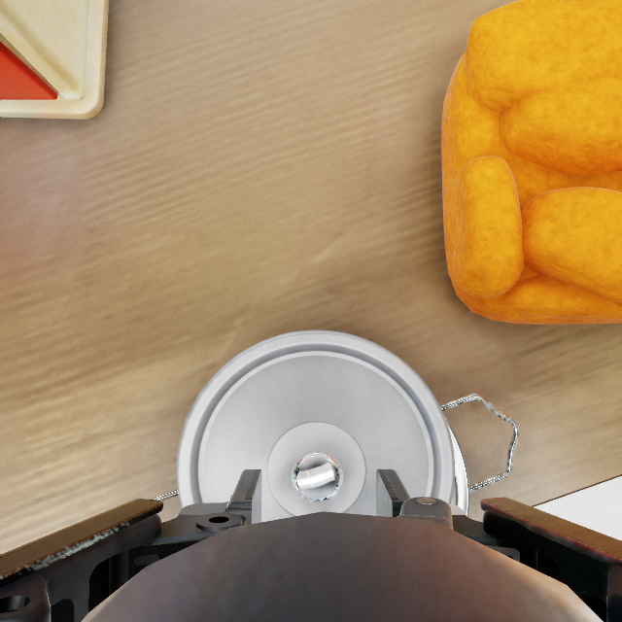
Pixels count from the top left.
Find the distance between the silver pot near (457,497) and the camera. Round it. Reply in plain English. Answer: About 21 cm.
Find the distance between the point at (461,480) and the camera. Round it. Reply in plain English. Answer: About 22 cm.
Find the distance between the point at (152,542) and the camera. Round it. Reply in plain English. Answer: About 13 cm.
